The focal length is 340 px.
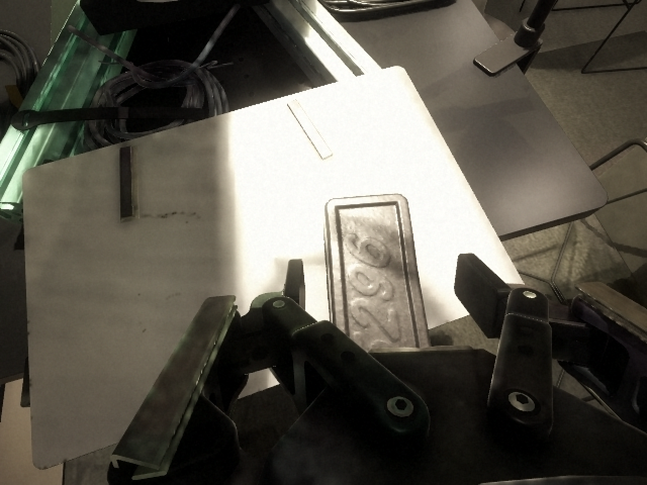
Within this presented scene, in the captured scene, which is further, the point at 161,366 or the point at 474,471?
the point at 161,366

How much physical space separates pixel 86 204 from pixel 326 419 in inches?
9.53

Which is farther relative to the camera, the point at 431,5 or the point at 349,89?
the point at 431,5

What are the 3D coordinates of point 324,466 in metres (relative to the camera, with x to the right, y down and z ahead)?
(0.000, 0.043, 0.067)

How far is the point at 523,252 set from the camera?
4.148ft

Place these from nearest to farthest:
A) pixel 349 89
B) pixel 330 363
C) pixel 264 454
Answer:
pixel 330 363 → pixel 349 89 → pixel 264 454

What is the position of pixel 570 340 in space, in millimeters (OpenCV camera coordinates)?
(82, 32, 113)

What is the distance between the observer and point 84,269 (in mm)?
223

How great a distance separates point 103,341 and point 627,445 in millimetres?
239

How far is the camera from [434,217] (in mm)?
232

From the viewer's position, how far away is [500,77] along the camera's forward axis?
0.349 m

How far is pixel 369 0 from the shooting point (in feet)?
1.264

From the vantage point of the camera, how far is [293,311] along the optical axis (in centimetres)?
11.2

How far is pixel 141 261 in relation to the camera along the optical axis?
0.224m

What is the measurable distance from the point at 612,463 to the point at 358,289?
129mm

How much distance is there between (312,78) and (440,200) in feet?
0.605

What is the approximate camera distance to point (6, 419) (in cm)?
112.0
